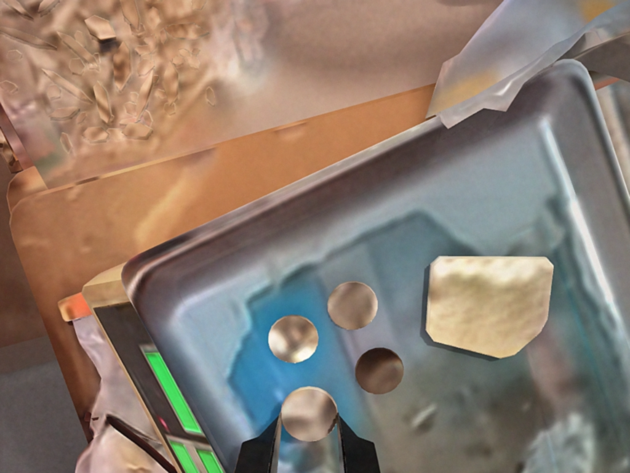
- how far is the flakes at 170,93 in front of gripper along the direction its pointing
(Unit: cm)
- Around 17.3cm
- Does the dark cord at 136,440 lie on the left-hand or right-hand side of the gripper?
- Left
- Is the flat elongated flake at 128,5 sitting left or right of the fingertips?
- Left
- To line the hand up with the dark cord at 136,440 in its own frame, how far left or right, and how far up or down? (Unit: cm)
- Left by 13.9cm, down by 10.3cm
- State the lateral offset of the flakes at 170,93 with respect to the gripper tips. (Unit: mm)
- Left by 109mm
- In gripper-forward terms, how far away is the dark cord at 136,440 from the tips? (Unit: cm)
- Around 14.6cm
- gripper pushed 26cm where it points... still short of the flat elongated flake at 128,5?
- No
